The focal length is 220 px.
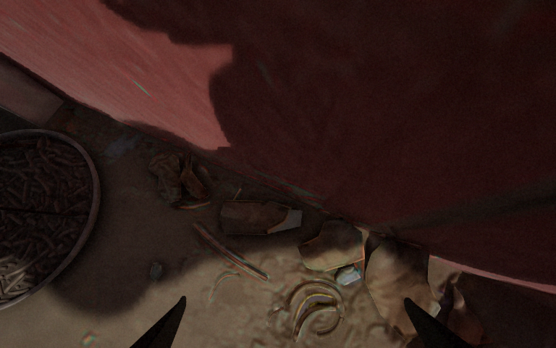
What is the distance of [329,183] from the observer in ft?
0.440

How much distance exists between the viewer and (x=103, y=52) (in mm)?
106

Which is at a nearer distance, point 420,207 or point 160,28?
point 160,28

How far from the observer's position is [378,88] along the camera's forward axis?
2.31 inches

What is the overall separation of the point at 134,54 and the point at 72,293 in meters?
0.207

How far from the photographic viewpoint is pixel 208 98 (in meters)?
0.103

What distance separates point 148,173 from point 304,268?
0.173 m

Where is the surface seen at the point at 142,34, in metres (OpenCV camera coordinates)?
(-0.050, -0.052, 0.081)

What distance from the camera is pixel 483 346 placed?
0.556 feet

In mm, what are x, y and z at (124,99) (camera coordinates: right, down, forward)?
(-110, -53, 156)

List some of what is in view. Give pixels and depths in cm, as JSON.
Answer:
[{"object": "tan leaf", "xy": [329, 254], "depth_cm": 18.0}, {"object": "brown leaf", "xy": [169, 191], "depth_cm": 20.2}, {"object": "straw", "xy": [196, 229], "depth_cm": 19.5}, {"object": "flat angular scrap", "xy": [263, 218], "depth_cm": 19.2}]

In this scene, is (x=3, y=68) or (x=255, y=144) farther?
(x=3, y=68)

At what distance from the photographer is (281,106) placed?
8.5cm

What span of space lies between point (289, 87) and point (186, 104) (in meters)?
0.071

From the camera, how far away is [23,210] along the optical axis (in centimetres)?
16.5

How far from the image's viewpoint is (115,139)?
225mm

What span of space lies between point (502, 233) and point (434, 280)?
0.361 ft

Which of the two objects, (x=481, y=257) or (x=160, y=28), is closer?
(x=160, y=28)
